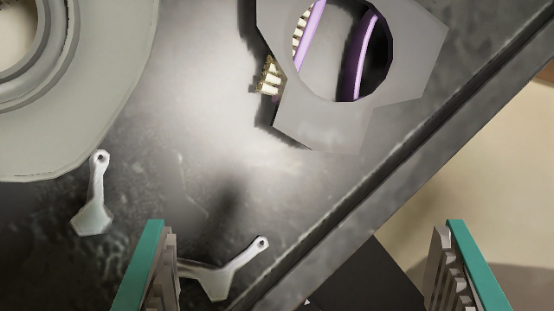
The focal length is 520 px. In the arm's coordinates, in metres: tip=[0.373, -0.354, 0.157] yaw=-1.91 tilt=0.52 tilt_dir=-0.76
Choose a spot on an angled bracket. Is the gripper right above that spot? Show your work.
Angled bracket: at (220, 276)
Spot straight below the gripper: (228, 178)
Offset right in the picture: about -0.006 m
Offset up in the picture: about -0.052 m
Picture right, in the arm's axes = (cos(yaw), sin(yaw)) = (cos(-1.91), sin(-1.91)) = (-0.333, -0.943)
Picture up, in the arm's axes = (-sin(yaw), cos(yaw)) = (0.943, -0.333)
Move = offset right * picture right + offset up * picture up = -0.006 * (-0.333, -0.943) + (-0.052) * (0.943, -0.333) = (-0.047, 0.023) m
New position = tip + move = (0.373, -0.354) + (-0.047, 0.023) = (0.326, -0.331) m
Length of the move = sqrt((-0.047)^2 + 0.023^2) = 0.052 m
Lined up (within 0.02 m)? 0.052 >= 0.02, so no
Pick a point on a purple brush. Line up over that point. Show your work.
Purple brush: at (351, 67)
Spot straight below the gripper: (228, 178)
Offset right in the picture: about 0.064 m
Offset up in the picture: about 0.058 m
Picture right, in the arm's axes = (cos(yaw), sin(yaw)) = (cos(-1.91), sin(-1.91)) = (-0.333, -0.943)
Picture up, in the arm's axes = (-sin(yaw), cos(yaw)) = (0.943, -0.333)
Move = offset right * picture right + offset up * picture up = 0.064 * (-0.333, -0.943) + 0.058 * (0.943, -0.333) = (0.033, -0.080) m
New position = tip + move = (0.373, -0.354) + (0.033, -0.080) = (0.406, -0.434) m
Length of the move = sqrt(0.033^2 + (-0.080)^2) = 0.087 m
Lined up to begin with (within 0.02 m)? 0.087 >= 0.02, so no
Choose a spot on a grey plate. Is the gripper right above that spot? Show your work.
Grey plate: at (413, 67)
Spot straight below the gripper: (228, 178)
Offset right in the picture: about 0.091 m
Offset up in the picture: about 0.057 m
Picture right, in the arm's axes = (cos(yaw), sin(yaw)) = (cos(-1.91), sin(-1.91)) = (-0.333, -0.943)
Picture up, in the arm's axes = (-sin(yaw), cos(yaw)) = (0.943, -0.333)
Move = offset right * picture right + offset up * picture up = 0.091 * (-0.333, -0.943) + 0.057 * (0.943, -0.333) = (0.023, -0.105) m
New position = tip + move = (0.373, -0.354) + (0.023, -0.105) = (0.396, -0.459) m
Length of the move = sqrt(0.023^2 + (-0.105)^2) = 0.107 m
Lined up (within 0.02 m)? 0.107 >= 0.02, so no
